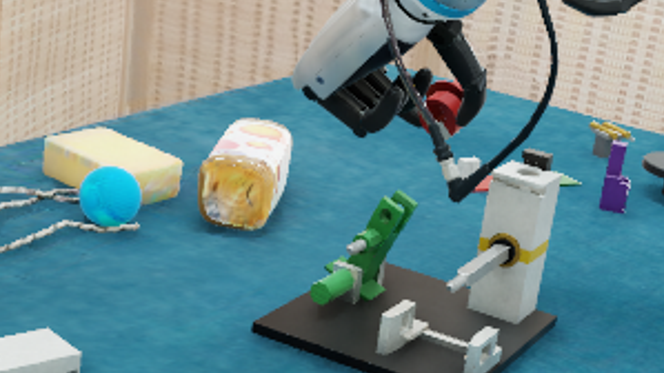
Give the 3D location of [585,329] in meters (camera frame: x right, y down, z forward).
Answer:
(0.191, 0.108, 1.015)

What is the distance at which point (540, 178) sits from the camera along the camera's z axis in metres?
0.963

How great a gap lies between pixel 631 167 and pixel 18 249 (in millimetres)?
724

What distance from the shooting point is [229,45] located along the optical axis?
202.3 centimetres

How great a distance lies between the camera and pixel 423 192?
1.289 m

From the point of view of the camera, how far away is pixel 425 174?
134.6 cm

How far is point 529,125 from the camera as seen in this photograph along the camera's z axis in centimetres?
74.3

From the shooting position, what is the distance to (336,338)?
0.915m

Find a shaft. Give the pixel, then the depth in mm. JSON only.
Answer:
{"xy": [474, 267], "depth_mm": 919}

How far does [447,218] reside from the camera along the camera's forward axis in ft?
4.012

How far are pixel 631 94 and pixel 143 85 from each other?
0.764m

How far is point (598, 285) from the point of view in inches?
43.69

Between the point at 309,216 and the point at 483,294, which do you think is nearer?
the point at 483,294

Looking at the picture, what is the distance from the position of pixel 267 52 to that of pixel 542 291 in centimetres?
99.6

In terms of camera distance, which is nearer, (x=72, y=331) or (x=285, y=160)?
(x=72, y=331)

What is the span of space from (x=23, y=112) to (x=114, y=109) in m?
0.330

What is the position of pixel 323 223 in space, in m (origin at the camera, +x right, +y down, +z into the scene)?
(-0.008, 0.032, 1.167)

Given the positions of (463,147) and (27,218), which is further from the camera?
(463,147)
